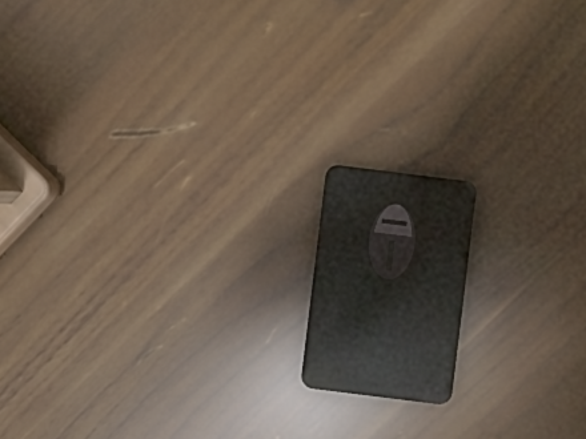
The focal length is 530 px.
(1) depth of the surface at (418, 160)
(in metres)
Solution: 0.227 m
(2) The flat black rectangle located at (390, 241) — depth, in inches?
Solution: 8.9 in
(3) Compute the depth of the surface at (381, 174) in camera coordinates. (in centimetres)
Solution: 22.8 cm
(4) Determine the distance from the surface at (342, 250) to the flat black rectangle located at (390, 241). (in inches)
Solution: 0.8 in
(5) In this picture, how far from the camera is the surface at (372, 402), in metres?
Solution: 0.236 m
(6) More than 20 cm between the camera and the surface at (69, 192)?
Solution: yes
